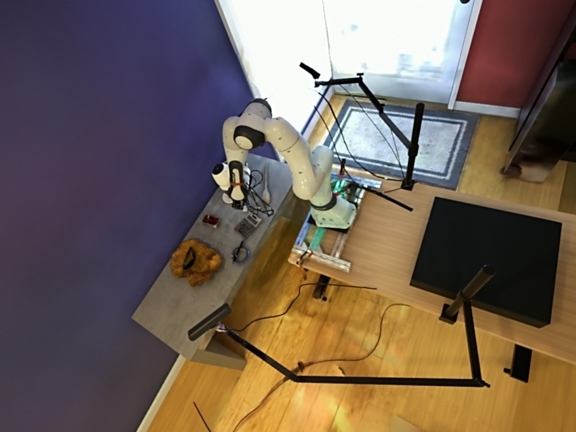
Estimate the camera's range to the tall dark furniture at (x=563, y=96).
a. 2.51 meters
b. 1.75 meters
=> b
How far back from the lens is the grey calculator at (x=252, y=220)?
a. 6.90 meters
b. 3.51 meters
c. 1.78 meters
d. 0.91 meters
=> c
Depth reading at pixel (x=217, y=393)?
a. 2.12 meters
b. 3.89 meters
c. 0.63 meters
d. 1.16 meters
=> a
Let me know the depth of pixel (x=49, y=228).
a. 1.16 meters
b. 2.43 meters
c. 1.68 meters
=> a
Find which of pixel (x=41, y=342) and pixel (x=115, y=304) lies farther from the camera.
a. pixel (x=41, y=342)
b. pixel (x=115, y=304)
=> b
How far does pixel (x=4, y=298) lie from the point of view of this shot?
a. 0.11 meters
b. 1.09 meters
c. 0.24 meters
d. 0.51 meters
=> b
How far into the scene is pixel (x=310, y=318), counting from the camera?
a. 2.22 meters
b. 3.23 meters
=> a
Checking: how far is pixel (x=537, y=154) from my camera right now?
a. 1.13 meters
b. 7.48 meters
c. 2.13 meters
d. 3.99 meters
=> c
